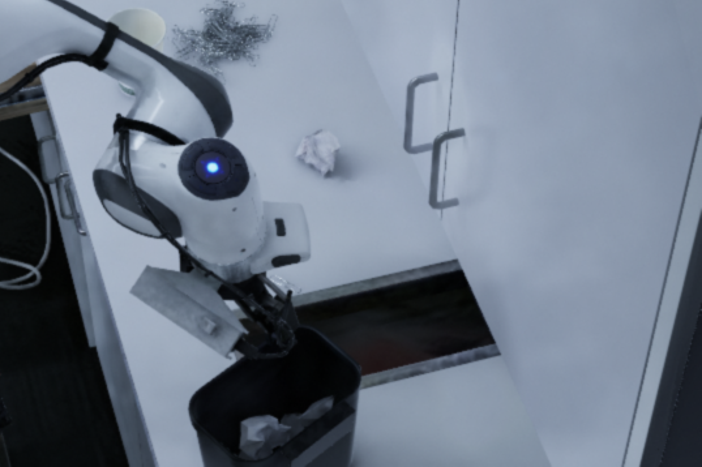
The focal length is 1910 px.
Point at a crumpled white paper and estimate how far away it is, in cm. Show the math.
Position in the image: (320, 151)
Opposite edges: (311, 163), (333, 134)
Apparent size = √((333 − 311)² + (163 − 134)²) = 36 px
Actual size ≈ 5.0 cm
Distance = focal length × actual size / apparent size = 1910 × 5.0 / 36 = 265.3 cm
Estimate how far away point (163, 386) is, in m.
2.37
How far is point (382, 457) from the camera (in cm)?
230.1
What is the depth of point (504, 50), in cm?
160.6
